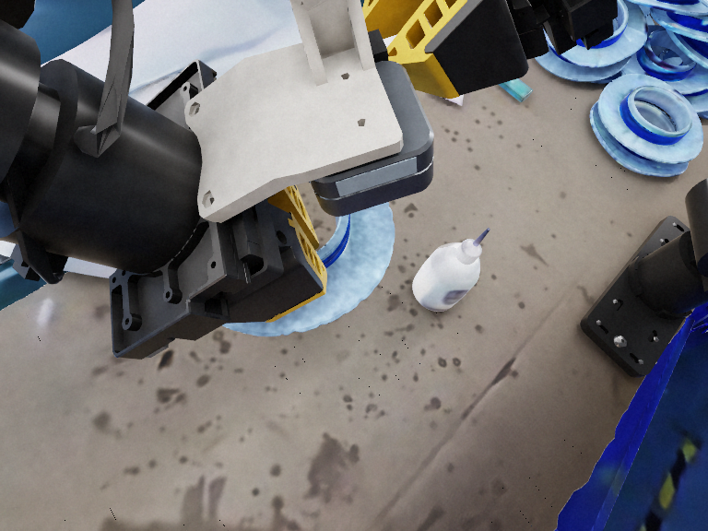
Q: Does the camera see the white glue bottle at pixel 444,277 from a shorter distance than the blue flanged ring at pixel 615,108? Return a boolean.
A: true
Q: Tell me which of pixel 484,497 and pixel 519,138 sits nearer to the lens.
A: pixel 484,497
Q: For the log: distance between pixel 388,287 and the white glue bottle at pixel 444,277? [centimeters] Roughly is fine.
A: around 6 centimetres
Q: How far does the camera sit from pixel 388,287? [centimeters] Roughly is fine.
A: around 42 centimetres
